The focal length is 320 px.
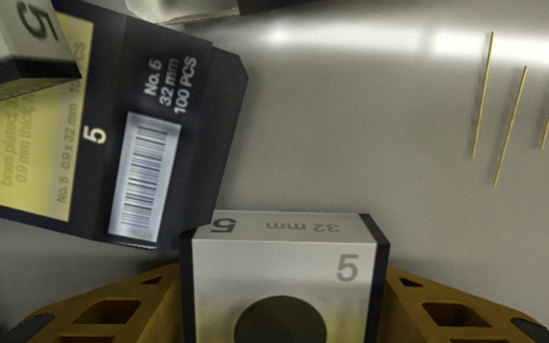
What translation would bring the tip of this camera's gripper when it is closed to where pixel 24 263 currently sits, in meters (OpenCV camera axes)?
(-0.077, -0.003, 0.000)

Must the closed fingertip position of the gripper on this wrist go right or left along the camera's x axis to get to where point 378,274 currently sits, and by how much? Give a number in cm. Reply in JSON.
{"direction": "right", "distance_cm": 2.4}

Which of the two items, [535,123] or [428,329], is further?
[535,123]

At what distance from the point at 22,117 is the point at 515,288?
0.141 meters

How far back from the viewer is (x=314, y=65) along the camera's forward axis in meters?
0.082

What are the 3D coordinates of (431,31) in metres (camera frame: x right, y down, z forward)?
(0.039, -0.035, 0.080)

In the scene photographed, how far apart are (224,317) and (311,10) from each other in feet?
0.260

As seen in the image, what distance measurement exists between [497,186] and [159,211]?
0.092 metres

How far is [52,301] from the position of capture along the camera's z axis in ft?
0.329

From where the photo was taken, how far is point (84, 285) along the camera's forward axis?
99mm

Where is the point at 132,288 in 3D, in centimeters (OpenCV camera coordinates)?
(-3.4, 2.8, 7.6)

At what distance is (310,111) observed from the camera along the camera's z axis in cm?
8.5

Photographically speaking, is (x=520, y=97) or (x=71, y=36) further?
(x=520, y=97)

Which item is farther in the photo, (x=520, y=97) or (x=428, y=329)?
(x=520, y=97)

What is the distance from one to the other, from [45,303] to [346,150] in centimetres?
10.4

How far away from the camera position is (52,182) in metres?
0.071

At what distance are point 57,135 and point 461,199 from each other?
10.4 cm

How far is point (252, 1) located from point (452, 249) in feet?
0.289

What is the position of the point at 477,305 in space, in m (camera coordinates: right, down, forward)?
(0.044, 0.029, 0.070)

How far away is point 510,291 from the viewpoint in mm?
101

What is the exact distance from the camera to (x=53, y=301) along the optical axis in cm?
10.0

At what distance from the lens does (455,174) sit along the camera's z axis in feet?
0.296

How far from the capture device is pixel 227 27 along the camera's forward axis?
0.259 ft

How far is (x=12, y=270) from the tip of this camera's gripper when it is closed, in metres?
0.081
